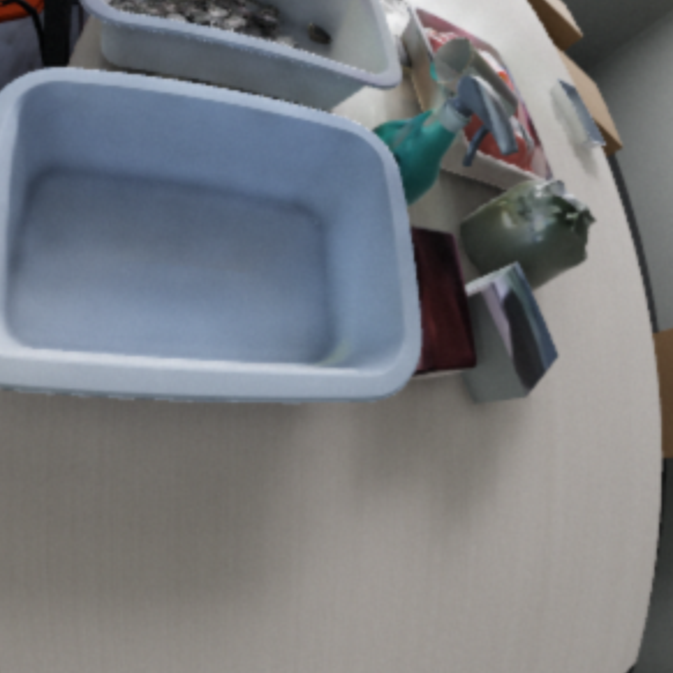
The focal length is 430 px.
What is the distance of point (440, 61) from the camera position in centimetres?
48.0

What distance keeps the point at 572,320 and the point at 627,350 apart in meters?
0.248

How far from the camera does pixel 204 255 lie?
1.157ft

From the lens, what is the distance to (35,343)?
0.877 ft

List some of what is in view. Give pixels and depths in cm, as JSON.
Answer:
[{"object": "grey green plastic bag", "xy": [493, 232], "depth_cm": 49.5}, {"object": "grey box", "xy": [505, 352], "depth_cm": 42.0}, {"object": "light blue tub", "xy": [209, 227], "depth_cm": 36.0}]

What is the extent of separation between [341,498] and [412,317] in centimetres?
17.4

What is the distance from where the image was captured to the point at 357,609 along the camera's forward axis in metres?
0.364

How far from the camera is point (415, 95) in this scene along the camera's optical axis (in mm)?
563

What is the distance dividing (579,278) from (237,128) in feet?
2.096

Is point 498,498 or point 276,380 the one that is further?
point 498,498

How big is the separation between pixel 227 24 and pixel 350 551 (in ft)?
1.797

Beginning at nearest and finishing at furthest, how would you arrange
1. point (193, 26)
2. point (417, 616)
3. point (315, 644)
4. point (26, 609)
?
point (26, 609) → point (193, 26) → point (315, 644) → point (417, 616)

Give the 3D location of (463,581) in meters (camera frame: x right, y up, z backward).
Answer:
(0.156, -0.279, -0.436)

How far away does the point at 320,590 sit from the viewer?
34.9cm

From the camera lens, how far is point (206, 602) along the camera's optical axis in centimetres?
29.8

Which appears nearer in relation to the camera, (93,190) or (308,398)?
(308,398)

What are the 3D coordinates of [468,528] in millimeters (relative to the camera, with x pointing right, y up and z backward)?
(156, -216, -450)

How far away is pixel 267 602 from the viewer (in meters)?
0.323
